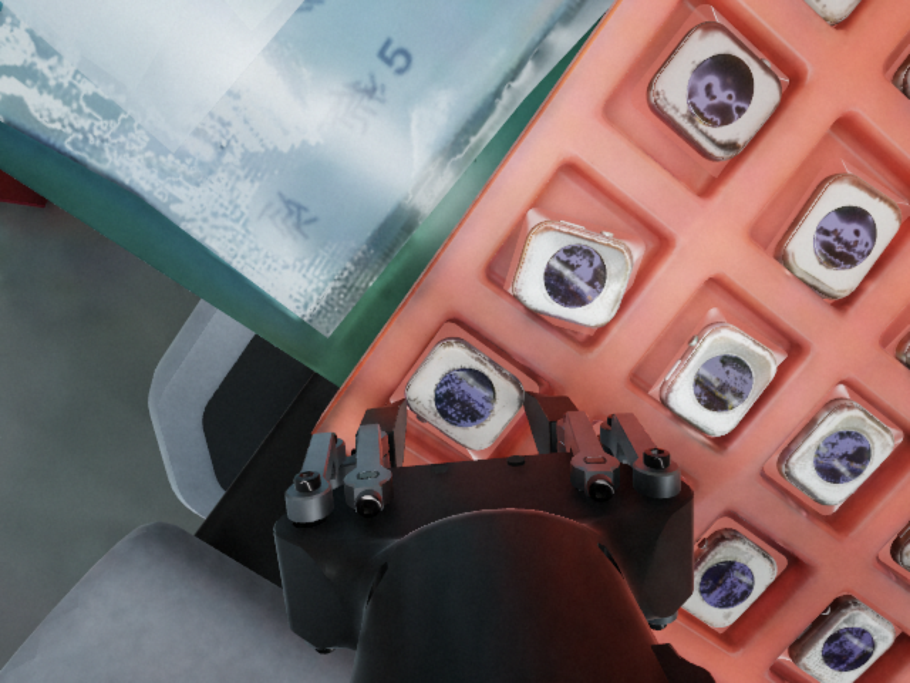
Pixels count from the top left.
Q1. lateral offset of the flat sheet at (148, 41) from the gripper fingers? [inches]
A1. Maybe 4.9 in left.

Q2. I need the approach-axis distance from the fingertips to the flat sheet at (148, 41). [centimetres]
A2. 0.7 cm.

